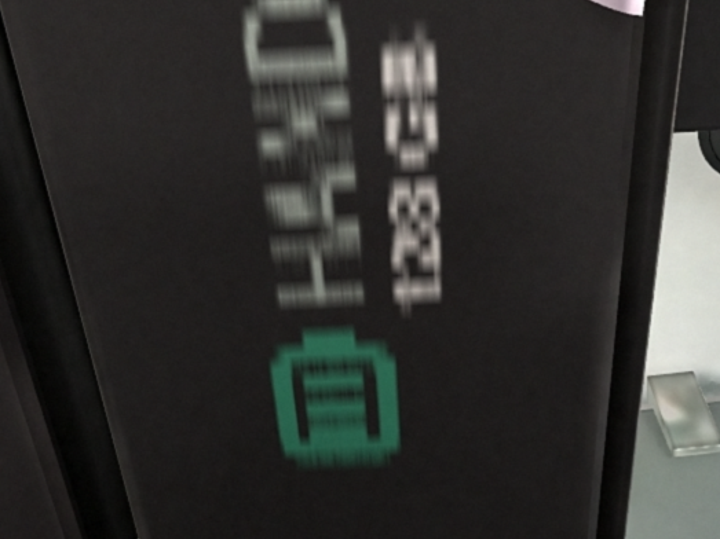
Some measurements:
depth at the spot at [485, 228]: 58 millimeters
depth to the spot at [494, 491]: 69 millimeters
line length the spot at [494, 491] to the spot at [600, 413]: 10 millimeters
